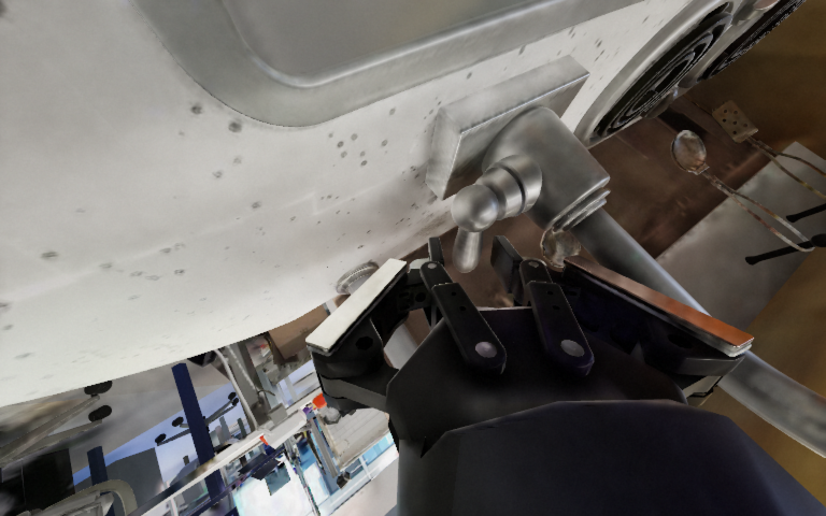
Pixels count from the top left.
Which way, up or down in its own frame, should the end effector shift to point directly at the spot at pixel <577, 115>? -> Up.
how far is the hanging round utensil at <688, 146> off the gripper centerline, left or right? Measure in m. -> Right: 0.255 meters.
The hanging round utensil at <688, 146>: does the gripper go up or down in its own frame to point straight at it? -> Up.
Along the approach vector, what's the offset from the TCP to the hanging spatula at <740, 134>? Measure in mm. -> Approximately 162 millimeters.
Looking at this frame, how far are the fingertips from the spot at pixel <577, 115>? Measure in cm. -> Approximately 16.4 centimeters.
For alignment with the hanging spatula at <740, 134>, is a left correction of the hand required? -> Nope.
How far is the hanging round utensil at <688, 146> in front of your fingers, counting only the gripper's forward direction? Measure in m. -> Approximately 0.138 meters.
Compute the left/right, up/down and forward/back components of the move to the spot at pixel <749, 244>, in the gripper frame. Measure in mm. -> Right: 322 millimeters, down: 38 millimeters, forward: 91 millimeters.
